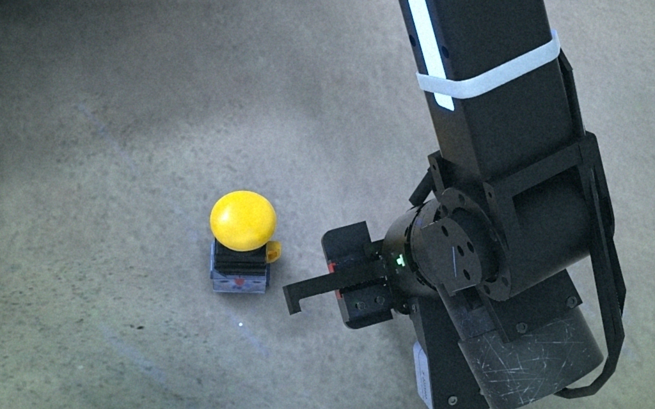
Operator: How far is the spot at (421, 321) from where the picture was taken?
Robot: About 82.3 cm
Operator: What's the range from the camera to the spot at (105, 113)?
Robot: About 100.1 cm
Operator: i need the depth for the spot at (619, 404)
Robot: About 92.2 cm
Operator: Camera distance of the spot at (564, 388)?
Robot: About 75.9 cm
